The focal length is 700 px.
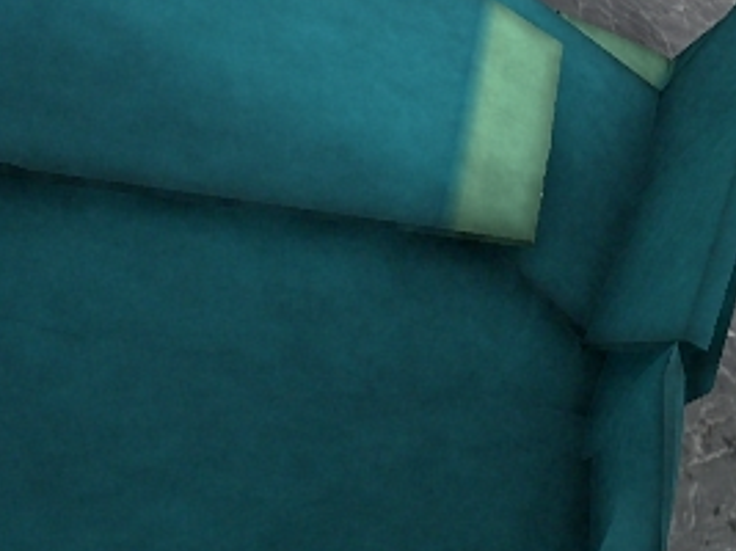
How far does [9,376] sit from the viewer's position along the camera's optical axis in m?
0.142

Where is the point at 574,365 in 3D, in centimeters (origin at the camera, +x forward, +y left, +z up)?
(17.7, -5.4, -2.3)

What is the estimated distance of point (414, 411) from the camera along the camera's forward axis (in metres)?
0.160

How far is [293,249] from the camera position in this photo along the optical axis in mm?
162

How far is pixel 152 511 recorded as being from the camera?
0.142 m

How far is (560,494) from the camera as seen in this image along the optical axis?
0.163 meters

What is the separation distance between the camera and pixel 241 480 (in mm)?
147

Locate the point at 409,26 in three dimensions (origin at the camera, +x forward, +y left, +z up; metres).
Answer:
(0.175, -0.013, 0.058)

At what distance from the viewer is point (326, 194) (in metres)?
0.160

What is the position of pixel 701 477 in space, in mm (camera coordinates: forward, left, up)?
(188, -98, -61)

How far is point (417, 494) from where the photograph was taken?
0.509ft

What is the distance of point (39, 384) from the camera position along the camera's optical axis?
14.3 centimetres
